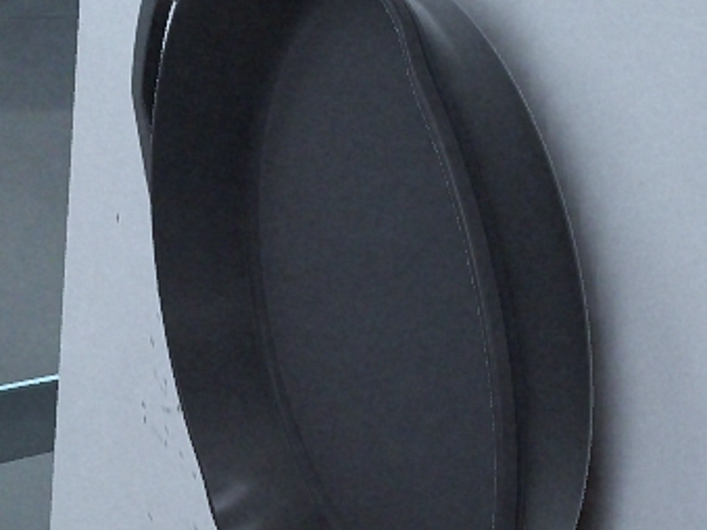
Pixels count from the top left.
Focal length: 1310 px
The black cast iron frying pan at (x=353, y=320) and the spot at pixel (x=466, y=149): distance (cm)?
13.6 centimeters.
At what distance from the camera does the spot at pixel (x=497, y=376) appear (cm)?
27.2 centimeters.
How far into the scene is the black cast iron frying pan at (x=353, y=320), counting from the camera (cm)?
40.5 centimeters.
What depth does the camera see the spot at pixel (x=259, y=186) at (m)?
0.454 meters.
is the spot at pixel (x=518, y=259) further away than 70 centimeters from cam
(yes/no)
No.
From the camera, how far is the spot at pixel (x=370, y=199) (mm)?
382 millimeters.
